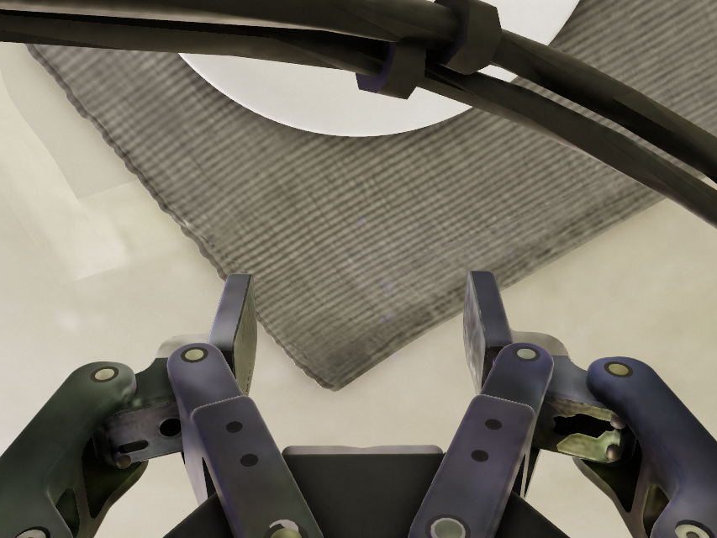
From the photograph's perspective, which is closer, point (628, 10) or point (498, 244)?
point (628, 10)

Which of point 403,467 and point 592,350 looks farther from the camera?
point 592,350

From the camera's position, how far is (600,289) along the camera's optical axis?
11.57 inches

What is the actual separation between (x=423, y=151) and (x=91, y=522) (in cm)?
16.1

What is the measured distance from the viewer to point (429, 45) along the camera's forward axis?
77 mm

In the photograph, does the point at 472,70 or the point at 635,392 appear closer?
the point at 472,70

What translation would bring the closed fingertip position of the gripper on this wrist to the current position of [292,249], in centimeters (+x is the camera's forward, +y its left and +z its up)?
(6.5, 2.5, 1.5)

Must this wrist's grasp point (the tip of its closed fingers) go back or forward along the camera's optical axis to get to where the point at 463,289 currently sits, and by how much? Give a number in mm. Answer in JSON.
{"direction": "forward", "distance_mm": 76}

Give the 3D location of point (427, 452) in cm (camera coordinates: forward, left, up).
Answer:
(14.2, -1.3, -3.4)

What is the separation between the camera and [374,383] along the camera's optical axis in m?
0.314

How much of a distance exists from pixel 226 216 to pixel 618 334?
0.162m

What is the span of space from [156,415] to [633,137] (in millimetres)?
186

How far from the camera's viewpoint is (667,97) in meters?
0.253

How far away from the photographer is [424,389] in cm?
31.7

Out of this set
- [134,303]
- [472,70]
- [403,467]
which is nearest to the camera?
[472,70]

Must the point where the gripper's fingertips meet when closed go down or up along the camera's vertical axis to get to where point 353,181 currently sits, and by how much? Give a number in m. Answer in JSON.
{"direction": "up", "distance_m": 0.038}

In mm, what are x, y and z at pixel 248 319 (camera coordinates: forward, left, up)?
(194, 28, -13)

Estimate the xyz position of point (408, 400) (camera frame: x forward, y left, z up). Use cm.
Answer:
(31.9, -2.1, -5.5)

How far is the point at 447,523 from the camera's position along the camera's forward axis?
0.117 metres

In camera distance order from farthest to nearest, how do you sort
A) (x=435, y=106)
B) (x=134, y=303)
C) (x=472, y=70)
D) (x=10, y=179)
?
(x=134, y=303)
(x=10, y=179)
(x=435, y=106)
(x=472, y=70)

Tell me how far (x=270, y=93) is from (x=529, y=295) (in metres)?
0.128

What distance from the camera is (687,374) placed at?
315 millimetres

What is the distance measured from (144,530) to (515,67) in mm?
331

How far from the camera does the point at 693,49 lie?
245 millimetres

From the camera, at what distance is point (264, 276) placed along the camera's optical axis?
284 millimetres

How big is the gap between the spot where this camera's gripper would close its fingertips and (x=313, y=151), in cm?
6.9
